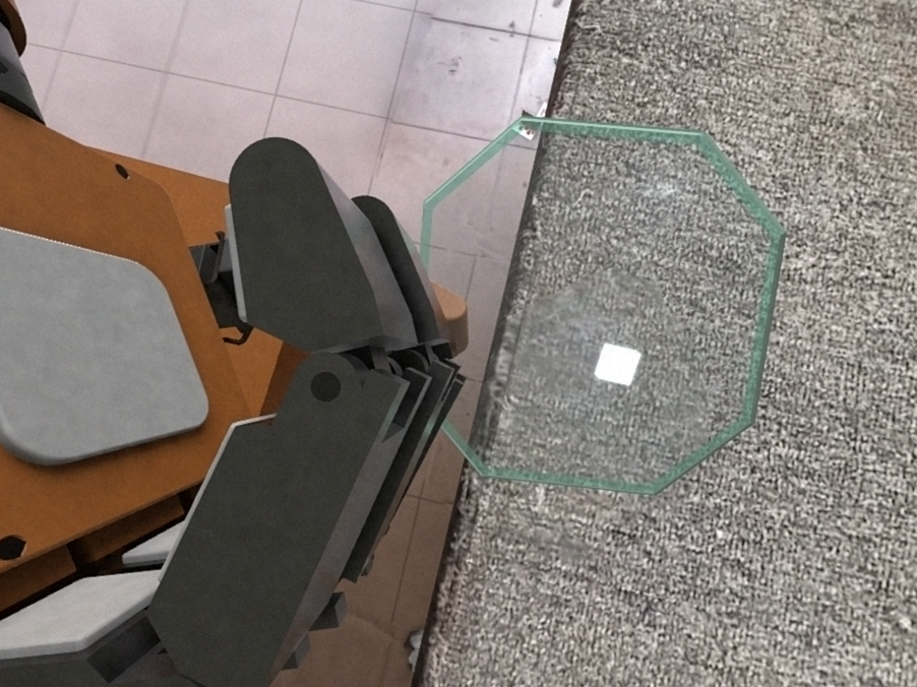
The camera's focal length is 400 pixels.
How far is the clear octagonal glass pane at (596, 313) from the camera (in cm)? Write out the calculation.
Actual span ≈ 14.5 cm
Opposite edges: (581, 487), (613, 123)
Span in pixels = √((613 - 581)² + (487 - 123)²) = 365 px
Distance = focal length · actual span / span in pixels = 400 · 14.5 / 365 = 15.9 cm
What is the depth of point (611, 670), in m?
0.186
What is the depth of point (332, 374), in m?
0.064
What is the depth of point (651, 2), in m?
0.210
